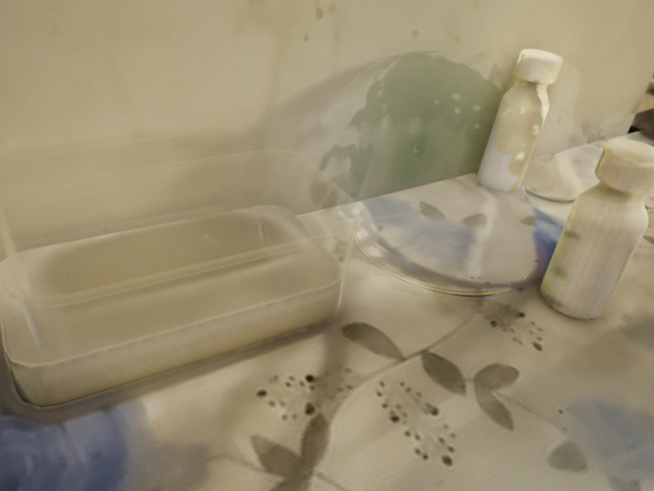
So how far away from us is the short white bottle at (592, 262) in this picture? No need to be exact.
about 31 cm
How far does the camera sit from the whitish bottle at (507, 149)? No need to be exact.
about 44 cm
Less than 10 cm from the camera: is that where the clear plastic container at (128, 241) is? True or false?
false
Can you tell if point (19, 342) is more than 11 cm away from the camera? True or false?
true
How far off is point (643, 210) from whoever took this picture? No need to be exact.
about 30 cm
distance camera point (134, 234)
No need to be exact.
about 31 cm
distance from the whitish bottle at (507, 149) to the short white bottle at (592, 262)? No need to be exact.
about 15 cm
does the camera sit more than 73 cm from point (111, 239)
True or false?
false
